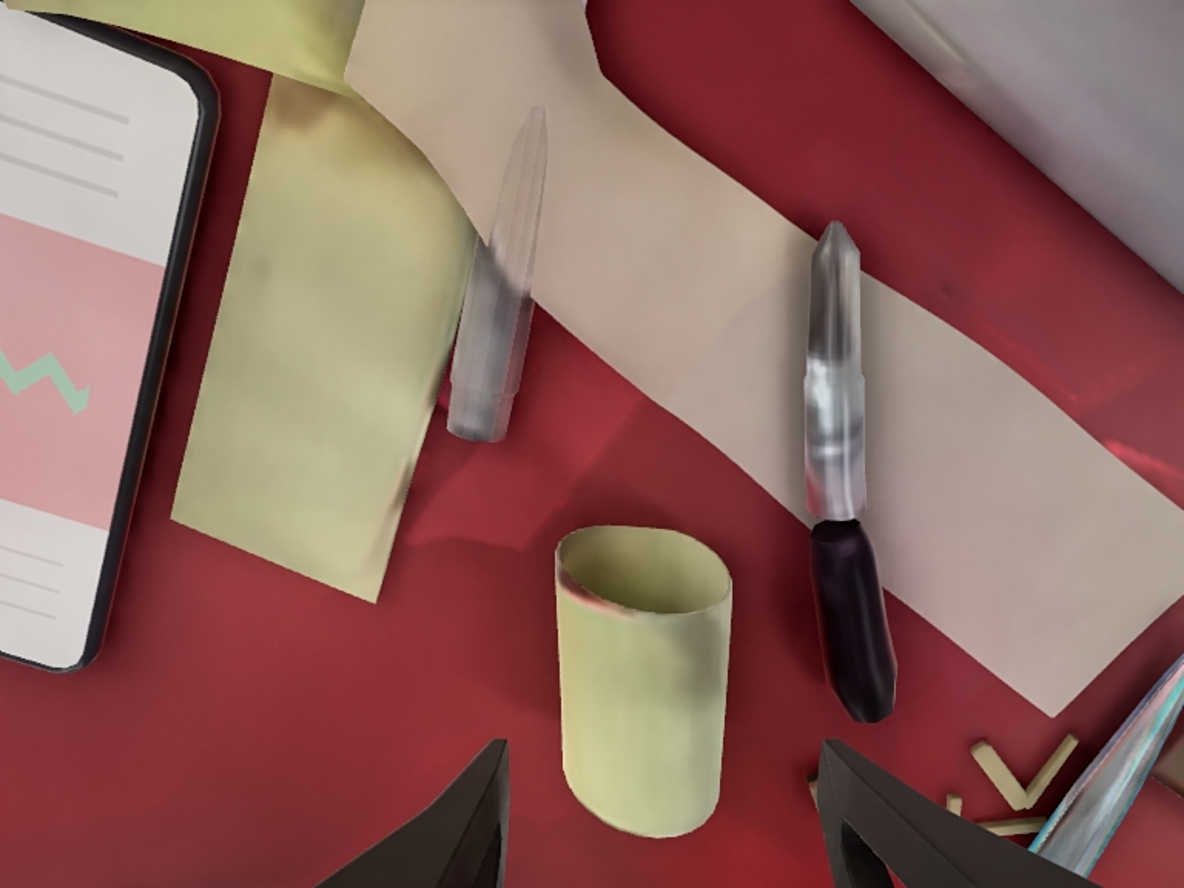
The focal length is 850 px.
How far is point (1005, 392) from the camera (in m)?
0.181
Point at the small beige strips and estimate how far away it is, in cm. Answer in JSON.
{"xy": [1007, 790], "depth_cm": 21.1}
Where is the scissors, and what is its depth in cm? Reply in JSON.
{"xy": [1081, 836], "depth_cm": 21.0}
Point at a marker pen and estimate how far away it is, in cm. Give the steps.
Pixel: (514, 261)
Edges: (500, 285), (520, 129)
Size in the image = √((520 - 500)² + (285 - 129)²) = 157 px
Real size ≈ 2.9 cm
Distance = focal length · real size / size in the image = 850 · 2.9 / 157 = 15.7 cm
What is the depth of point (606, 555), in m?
0.196
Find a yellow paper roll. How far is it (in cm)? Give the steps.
Pixel: (646, 757)
Edges: (643, 527), (643, 837)
Size in the image = 837 - 527 = 310 px
Real size ≈ 6.6 cm
Distance = focal length · real size / size in the image = 850 · 6.6 / 310 = 18.1 cm
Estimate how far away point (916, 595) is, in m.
0.196
